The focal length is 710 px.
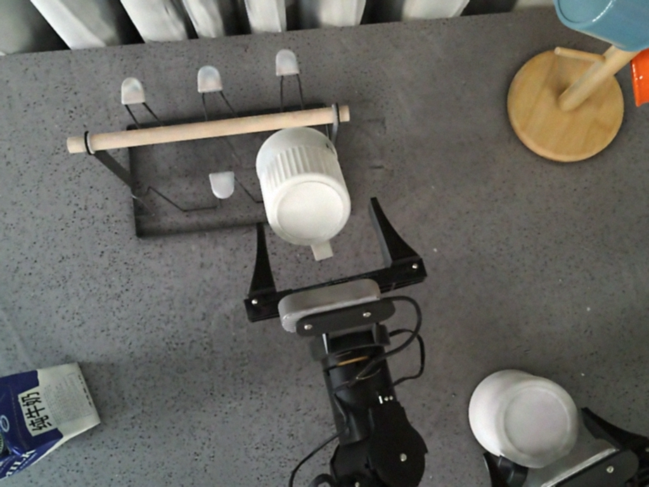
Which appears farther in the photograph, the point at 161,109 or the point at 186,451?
the point at 161,109

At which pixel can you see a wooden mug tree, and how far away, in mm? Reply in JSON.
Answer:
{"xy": [568, 103], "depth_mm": 783}

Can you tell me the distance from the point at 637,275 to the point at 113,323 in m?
0.581

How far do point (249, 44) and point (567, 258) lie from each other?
43.5 cm

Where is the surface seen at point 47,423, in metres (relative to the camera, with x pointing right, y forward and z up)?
(-0.250, 0.640, -0.162)

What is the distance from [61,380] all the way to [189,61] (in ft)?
1.232

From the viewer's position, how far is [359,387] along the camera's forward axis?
0.580m

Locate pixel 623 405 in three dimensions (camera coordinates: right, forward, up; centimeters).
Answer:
(32.6, 77.4, -17.6)

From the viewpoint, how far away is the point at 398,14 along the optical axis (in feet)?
2.863

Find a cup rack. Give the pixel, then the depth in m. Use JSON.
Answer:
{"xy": [144, 136], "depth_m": 0.619}

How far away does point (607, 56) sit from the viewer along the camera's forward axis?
67.3 cm

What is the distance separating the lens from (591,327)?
2.574 feet

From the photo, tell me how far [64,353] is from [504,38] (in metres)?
0.609

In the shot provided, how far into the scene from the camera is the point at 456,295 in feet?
2.577

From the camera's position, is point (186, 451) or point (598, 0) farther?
point (186, 451)

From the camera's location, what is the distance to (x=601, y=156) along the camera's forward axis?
81.1 centimetres

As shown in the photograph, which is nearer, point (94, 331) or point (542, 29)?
point (94, 331)

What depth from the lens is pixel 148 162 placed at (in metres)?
0.796

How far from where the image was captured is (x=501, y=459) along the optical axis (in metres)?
0.746

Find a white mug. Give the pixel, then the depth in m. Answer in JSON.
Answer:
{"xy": [312, 195], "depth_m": 0.631}
